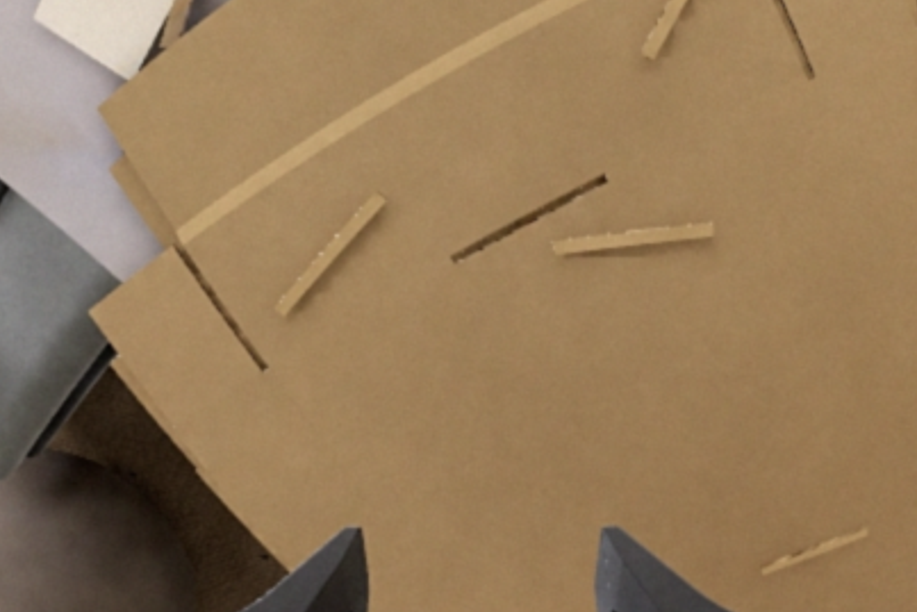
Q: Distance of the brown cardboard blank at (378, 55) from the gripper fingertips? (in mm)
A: I estimate 143 mm.
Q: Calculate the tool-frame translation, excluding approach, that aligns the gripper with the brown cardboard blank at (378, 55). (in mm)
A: It's 29 mm left and 81 mm up in the gripper's frame.
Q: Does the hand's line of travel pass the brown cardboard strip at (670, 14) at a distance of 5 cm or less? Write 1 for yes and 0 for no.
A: 0
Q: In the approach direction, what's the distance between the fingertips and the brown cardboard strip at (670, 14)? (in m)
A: Something like 0.112 m.
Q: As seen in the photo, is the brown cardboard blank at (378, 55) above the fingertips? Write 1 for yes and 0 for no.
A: 1.
